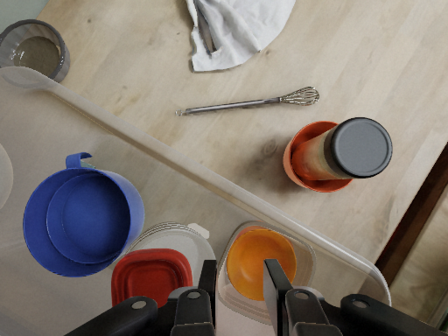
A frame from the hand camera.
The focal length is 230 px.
Which one, up or down in the camera frame, makes the tool point straight at the black-lidded jar at (304, 157)? up
how much left or right till im lined up with the black-lidded jar at (304, 157)
[cm] Leave out the unit. Count right as positive. 7.5
Is the utensil at (207, 38) less than 20 centimeters from the gripper's fingertips? True or false? False.
In the photo, does the metal whisk appear to the left of the hand? True or false? True.
